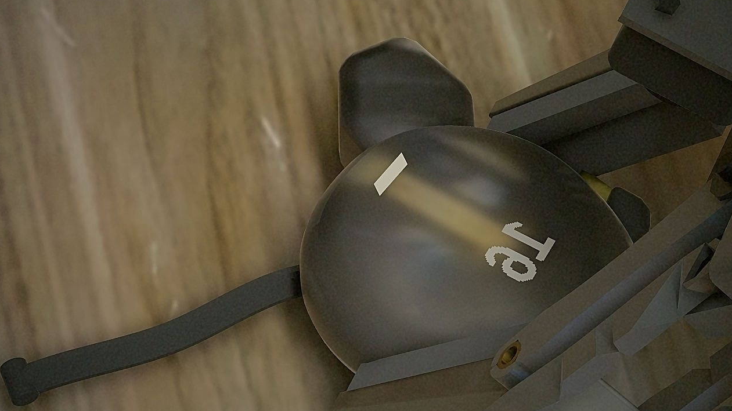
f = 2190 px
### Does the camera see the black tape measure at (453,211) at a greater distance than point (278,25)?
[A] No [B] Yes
[A] No

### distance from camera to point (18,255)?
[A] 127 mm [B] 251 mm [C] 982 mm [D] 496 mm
[D] 496 mm

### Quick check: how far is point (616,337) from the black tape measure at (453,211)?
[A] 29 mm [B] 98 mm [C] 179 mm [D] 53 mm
[B] 98 mm

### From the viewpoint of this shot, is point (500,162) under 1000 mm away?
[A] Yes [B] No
[A] Yes

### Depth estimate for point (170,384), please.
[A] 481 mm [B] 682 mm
[A] 481 mm

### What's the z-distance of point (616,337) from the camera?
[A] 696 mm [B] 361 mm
[B] 361 mm

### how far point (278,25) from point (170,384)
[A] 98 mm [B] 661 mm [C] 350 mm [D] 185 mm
[A] 98 mm

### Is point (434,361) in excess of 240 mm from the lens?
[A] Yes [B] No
[A] Yes

